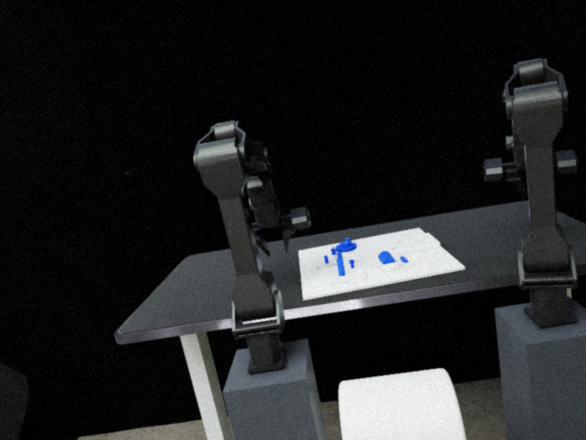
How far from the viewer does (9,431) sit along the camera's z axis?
1854mm

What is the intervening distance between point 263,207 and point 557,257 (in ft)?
1.915

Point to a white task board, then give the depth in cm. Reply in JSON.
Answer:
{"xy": [409, 244], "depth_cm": 126.5}

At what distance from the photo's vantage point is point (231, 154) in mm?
730

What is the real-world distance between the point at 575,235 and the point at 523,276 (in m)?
0.494

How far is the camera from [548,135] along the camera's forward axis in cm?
69.0

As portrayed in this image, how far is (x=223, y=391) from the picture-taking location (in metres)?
0.782

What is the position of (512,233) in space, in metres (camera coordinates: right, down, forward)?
(0.596, 0.037, 1.247)

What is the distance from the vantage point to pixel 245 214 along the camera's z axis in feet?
2.530

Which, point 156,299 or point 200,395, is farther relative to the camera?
point 200,395

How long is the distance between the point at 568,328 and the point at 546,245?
0.464ft

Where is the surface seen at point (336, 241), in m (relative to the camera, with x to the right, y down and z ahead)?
(0.138, 0.068, 1.498)

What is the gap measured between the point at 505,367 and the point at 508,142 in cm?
49.2

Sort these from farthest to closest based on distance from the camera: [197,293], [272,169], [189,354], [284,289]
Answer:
1. [189,354]
2. [197,293]
3. [284,289]
4. [272,169]

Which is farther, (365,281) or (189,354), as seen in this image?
(189,354)

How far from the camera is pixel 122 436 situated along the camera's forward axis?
7.084 feet

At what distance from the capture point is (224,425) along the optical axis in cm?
148.0

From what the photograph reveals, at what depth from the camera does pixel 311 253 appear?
1.393 m
